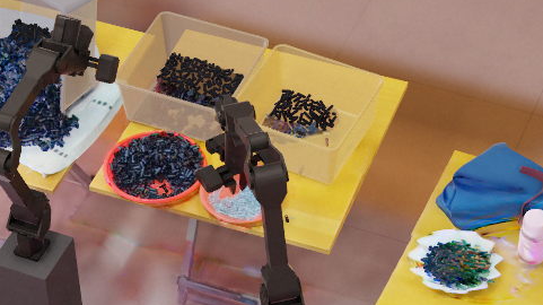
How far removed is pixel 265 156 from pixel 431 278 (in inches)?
18.35

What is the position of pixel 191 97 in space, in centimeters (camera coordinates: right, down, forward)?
(-19.8, -13.5, 451.1)

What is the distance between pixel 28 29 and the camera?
4.563m

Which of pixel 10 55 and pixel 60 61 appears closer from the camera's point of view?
pixel 60 61

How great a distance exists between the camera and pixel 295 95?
449.6 centimetres

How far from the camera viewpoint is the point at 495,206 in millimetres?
4164

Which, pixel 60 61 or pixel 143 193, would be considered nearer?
pixel 60 61

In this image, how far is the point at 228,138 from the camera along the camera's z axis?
13.311 feet

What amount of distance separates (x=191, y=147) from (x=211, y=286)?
43.6 cm

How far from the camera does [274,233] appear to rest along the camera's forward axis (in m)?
3.863

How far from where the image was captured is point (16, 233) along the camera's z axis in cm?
421.6

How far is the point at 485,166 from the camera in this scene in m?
4.174

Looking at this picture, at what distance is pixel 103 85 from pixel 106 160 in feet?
0.981

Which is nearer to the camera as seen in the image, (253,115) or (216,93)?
(253,115)

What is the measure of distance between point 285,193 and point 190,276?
2.975ft

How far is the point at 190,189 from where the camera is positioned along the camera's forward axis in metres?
4.264

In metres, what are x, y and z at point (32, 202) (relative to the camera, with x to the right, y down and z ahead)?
(-0.530, 0.111, 4.054)
